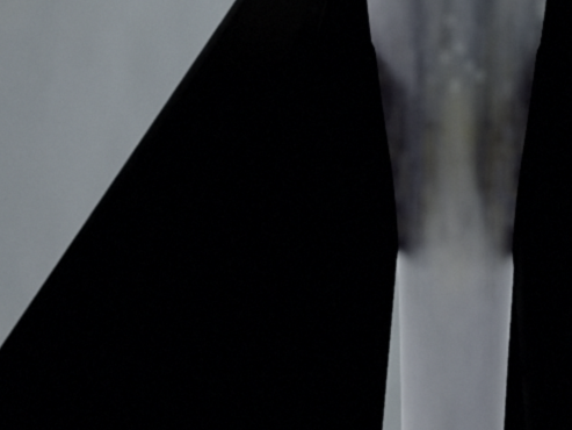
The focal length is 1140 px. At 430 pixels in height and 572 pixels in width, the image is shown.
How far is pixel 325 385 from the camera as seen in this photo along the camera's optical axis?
0.119ft

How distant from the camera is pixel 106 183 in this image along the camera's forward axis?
266mm

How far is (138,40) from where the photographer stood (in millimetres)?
276

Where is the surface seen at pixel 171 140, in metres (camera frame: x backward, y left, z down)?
(-0.047, 0.005, -0.003)

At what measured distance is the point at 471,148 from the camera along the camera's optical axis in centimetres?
5.8

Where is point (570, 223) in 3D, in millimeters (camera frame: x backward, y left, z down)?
(-41, -10, 0)

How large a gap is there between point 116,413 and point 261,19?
1.16 inches

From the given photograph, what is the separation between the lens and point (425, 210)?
69 mm

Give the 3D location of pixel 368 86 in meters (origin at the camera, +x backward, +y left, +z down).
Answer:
(-0.053, -0.004, -0.006)

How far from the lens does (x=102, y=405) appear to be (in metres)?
0.03

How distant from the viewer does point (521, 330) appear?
6.8cm

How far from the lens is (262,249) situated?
0.04 m

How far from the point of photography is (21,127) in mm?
240
